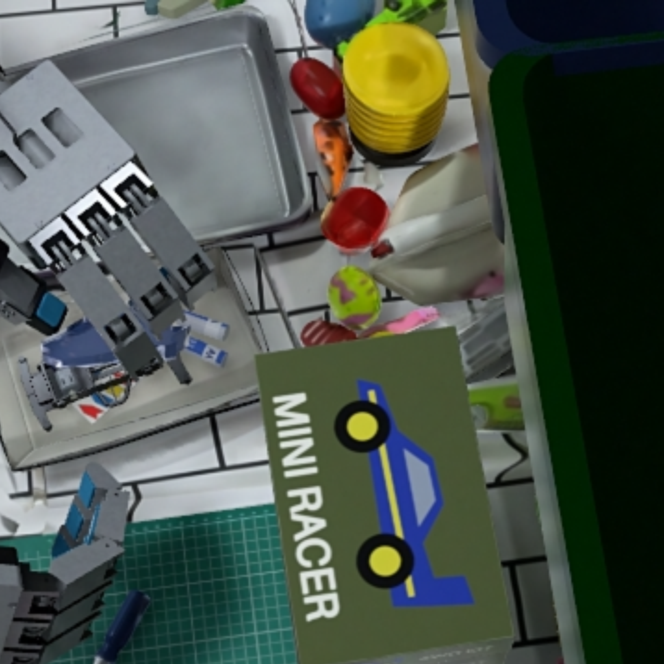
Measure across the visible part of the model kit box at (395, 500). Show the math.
Physical size ≈ 14.3 cm
Opposite edges: (278, 519), (485, 486)
Apparent size = sqrt((485 - 278)^2 + (519 - 486)^2) = 210 px
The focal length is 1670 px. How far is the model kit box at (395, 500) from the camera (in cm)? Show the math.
Distance from the camera = focal length * physical size / apparent size = 1670 * 14.3 / 210 = 113.7 cm
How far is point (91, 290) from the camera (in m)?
1.126
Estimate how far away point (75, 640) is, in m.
1.226
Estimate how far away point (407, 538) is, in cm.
113.3
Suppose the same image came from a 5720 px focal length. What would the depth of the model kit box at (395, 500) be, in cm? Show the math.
Distance from the camera = focal length * physical size / apparent size = 5720 * 14.3 / 210 = 389.5 cm
